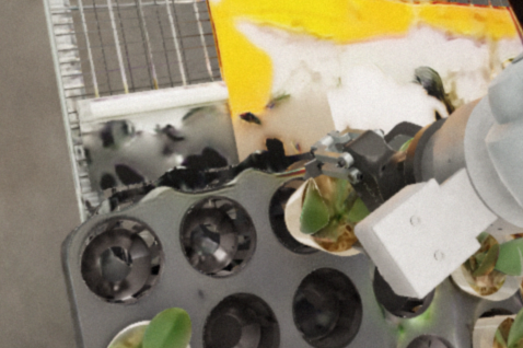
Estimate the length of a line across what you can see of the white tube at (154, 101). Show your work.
Real span ≈ 16.3 cm
Opposite edges: (79, 113), (227, 90)
Apparent span = √((227 - 79)² + (113 - 90)²) = 150 px
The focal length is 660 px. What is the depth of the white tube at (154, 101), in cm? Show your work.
Distance = focal length × real span / apparent span = 660 × 16.3 / 150 = 71.7 cm
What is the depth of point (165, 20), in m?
1.383
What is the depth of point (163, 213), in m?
0.595
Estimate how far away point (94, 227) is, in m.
0.570
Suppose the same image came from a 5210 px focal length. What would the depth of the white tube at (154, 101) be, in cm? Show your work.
Distance = focal length × real span / apparent span = 5210 × 16.3 / 150 = 566.2 cm
